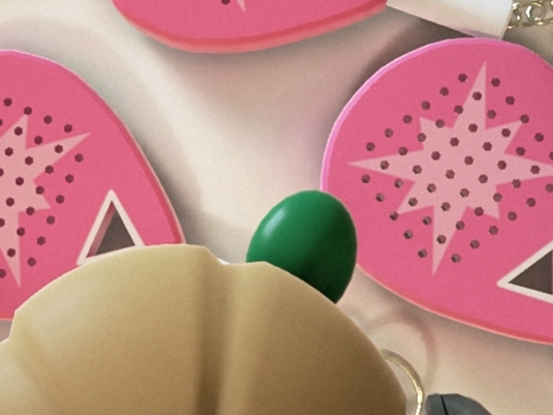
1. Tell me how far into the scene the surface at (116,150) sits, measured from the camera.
19.6cm.
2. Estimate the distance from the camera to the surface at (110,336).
8.6cm.
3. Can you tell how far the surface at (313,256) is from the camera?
10.0cm.
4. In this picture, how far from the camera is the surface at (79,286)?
8.9cm.
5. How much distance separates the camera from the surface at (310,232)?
10.1cm.
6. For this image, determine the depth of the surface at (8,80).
19.7cm.
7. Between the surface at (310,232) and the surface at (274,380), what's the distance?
1.8cm.
